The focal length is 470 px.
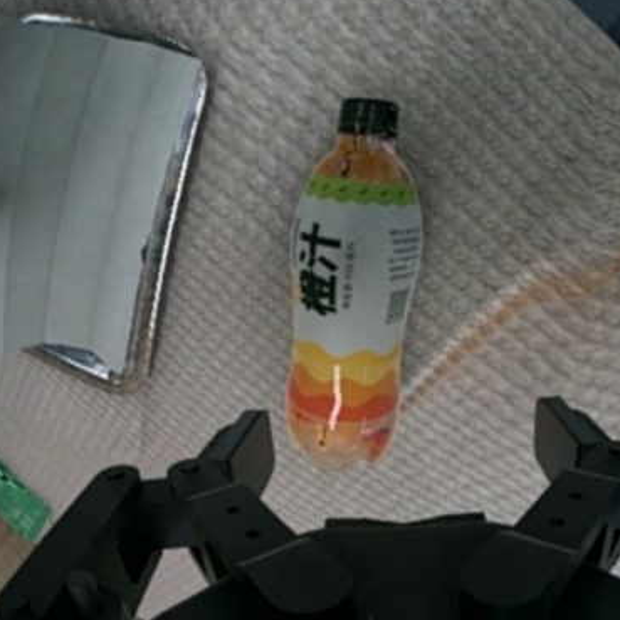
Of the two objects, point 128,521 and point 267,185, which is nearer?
point 128,521

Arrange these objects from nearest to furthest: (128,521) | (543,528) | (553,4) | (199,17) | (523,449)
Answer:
(543,528), (128,521), (553,4), (199,17), (523,449)

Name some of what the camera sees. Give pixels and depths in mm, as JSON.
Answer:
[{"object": "orange drink bottle", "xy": [330, 394], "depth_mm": 245}, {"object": "green packet", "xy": [19, 499], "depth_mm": 446}, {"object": "white rectangular sheet", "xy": [63, 126], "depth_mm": 246}]

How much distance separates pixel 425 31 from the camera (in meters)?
0.23

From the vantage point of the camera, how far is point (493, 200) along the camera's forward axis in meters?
0.26

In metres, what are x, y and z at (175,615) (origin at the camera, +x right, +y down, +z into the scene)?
(-0.023, 0.046, 0.060)

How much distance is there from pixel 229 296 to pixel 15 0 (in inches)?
11.73

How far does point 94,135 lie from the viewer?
0.26 m

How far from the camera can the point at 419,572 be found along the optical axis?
66mm

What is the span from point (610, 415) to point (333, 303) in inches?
9.05

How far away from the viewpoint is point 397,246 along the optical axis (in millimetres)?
216

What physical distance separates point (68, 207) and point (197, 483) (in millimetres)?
244

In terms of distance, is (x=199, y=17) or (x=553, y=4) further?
(x=199, y=17)

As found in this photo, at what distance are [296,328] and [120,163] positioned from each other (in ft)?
0.51

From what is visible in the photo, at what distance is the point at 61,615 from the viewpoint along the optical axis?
6.1 cm

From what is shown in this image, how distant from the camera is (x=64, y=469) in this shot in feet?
1.35

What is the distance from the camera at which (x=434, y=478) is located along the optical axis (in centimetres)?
33.1

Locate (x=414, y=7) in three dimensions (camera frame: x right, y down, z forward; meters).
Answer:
(0.053, -0.174, 0.226)
